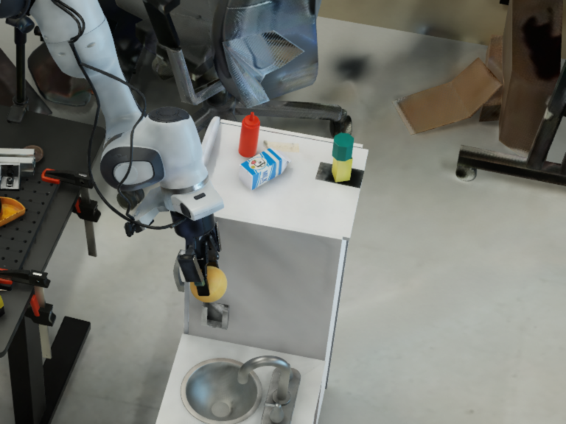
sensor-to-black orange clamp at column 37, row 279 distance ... 2.76m
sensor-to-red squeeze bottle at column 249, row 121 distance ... 2.84m
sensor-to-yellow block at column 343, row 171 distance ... 2.85m
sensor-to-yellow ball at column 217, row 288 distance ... 2.72m
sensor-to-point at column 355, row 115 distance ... 4.18m
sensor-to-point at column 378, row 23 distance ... 4.45m
